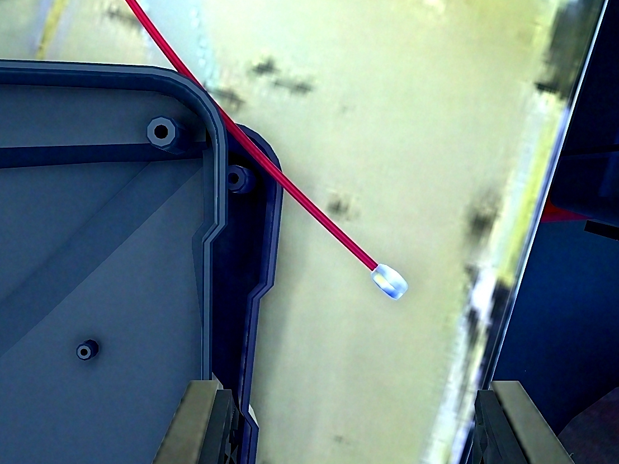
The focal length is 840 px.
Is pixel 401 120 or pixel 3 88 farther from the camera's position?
pixel 401 120

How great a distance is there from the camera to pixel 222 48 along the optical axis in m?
0.253

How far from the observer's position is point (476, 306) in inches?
10.06

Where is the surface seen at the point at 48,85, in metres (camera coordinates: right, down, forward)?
(-0.060, -0.034, 0.196)

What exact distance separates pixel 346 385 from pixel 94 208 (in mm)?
96

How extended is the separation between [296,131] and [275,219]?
0.045 metres

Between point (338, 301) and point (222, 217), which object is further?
point (338, 301)

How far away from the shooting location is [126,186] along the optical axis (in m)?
0.209

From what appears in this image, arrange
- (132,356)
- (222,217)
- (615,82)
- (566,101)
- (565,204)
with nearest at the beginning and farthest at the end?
(222,217)
(132,356)
(566,101)
(615,82)
(565,204)

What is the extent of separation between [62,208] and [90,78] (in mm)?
39

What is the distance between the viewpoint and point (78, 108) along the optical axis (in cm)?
19.7

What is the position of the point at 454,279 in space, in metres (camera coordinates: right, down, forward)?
(0.044, 0.014, 0.255)

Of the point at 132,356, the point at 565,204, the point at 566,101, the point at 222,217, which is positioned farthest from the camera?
the point at 565,204

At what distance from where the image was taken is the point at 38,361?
0.691ft

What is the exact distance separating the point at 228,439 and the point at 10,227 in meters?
0.126

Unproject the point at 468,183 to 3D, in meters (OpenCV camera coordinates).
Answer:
(0.048, -0.015, 0.254)

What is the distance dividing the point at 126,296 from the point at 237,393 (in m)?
0.058

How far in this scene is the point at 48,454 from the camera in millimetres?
212

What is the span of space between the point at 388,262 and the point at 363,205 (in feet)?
0.062

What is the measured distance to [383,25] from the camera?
25.2cm

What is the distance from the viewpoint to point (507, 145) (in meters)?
0.253

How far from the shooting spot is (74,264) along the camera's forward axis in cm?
21.1
